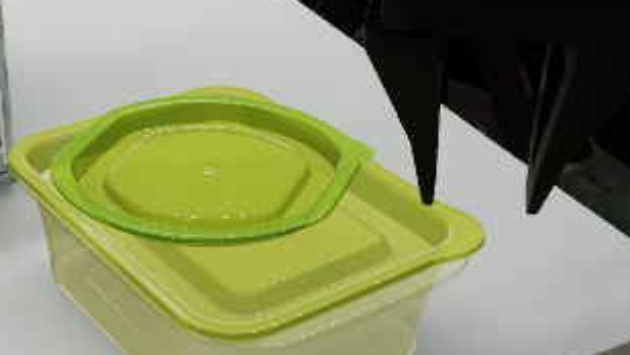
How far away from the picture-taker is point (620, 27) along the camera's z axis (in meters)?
0.294

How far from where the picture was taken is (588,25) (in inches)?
11.62

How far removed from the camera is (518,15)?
0.296 m

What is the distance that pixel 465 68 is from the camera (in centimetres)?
210.5

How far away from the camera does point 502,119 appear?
1.629 metres

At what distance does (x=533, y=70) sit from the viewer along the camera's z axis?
6.721ft

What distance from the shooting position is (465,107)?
6.874ft
